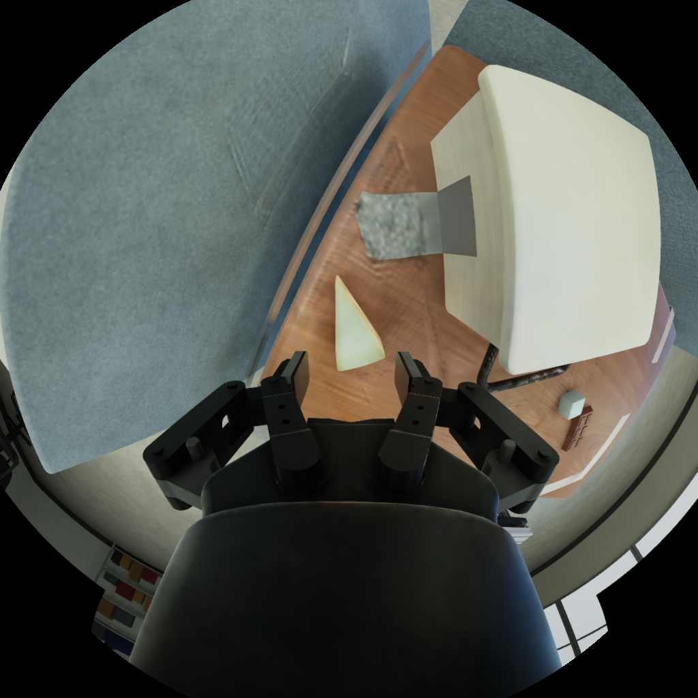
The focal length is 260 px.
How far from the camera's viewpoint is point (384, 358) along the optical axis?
213mm

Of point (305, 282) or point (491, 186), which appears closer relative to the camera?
point (491, 186)

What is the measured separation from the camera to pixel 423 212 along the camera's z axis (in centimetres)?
17.0

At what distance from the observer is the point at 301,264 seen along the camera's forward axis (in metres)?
0.34

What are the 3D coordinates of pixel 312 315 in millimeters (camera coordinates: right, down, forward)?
(-28, -25, 199)

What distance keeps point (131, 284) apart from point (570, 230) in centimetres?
24.1

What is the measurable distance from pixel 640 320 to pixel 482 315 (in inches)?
4.78

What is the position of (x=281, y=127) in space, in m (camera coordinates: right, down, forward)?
(-0.052, -0.171, 0.149)

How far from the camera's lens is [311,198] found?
10.03 inches

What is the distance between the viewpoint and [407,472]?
0.183ft

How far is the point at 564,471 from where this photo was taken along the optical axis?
0.29 metres

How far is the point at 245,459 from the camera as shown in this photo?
0.07 metres

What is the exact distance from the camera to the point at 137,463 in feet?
3.94

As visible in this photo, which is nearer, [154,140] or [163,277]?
[154,140]

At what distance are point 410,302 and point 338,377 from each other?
0.08 m

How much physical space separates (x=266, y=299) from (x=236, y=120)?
208 millimetres

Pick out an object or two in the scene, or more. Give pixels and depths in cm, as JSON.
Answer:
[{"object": "light blue cube", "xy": [573, 399], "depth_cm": 21.8}, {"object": "white drawer box", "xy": [580, 174], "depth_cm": 6.9}, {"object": "brown chocolate bar", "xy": [580, 425], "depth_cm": 24.1}, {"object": "yellow cheese wedge", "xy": [352, 337], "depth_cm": 16.9}]
